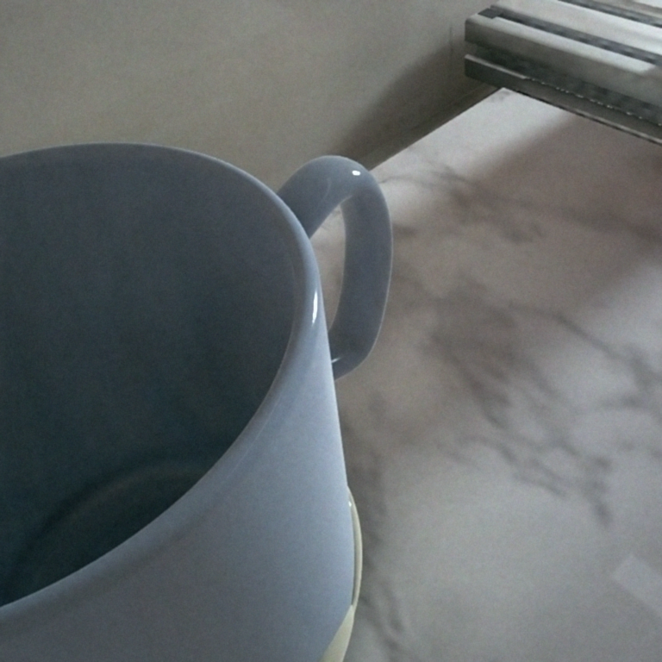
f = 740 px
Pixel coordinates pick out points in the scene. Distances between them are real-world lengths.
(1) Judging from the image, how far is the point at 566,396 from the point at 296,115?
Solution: About 19 cm.
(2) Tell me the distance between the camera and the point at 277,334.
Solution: About 13 cm.
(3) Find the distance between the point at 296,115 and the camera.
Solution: About 33 cm.
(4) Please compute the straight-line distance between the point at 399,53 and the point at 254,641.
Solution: About 31 cm.
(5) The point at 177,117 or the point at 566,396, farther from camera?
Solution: The point at 177,117.
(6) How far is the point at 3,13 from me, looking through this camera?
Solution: About 23 cm.
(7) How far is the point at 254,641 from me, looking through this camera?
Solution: About 10 cm.
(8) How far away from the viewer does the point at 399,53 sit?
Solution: About 35 cm.
